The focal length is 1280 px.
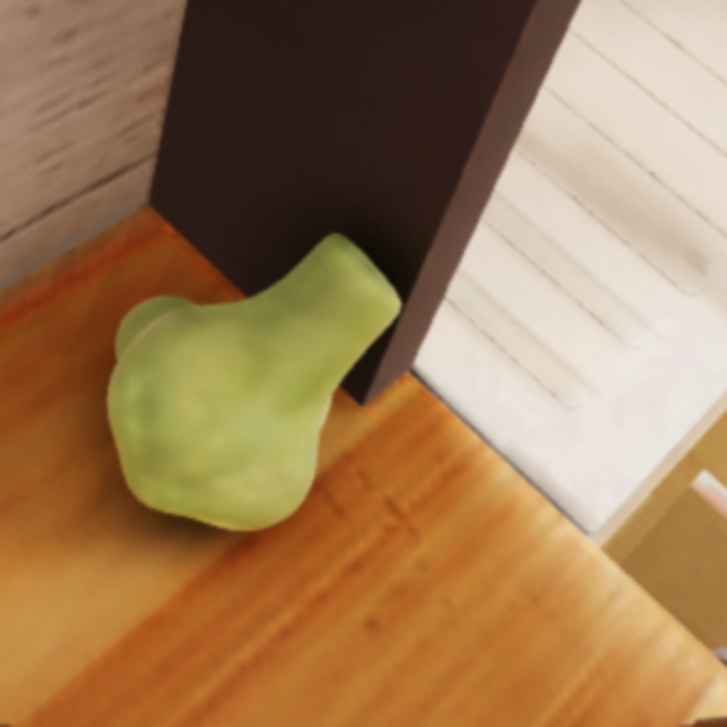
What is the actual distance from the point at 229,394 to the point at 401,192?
0.106 ft

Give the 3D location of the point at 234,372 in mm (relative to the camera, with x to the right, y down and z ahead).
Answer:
(-15, 1, 156)

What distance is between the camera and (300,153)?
0.168 metres

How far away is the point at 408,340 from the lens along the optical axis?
0.183m

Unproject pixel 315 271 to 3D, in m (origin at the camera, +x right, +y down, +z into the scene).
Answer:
(-0.006, -0.011, 0.159)

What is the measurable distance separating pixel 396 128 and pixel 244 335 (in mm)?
32

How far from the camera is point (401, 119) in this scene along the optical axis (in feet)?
0.496

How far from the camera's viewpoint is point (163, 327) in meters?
0.159

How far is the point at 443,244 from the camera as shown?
0.163 metres

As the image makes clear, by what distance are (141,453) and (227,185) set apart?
0.046 metres

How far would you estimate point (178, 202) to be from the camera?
0.194 meters

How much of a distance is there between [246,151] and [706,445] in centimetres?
19.7

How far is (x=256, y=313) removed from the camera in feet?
0.529

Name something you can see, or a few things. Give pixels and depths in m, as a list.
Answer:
- green toy vegetable (212, 431): 0.155 m

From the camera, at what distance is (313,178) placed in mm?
169

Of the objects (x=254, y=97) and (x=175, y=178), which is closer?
(x=254, y=97)
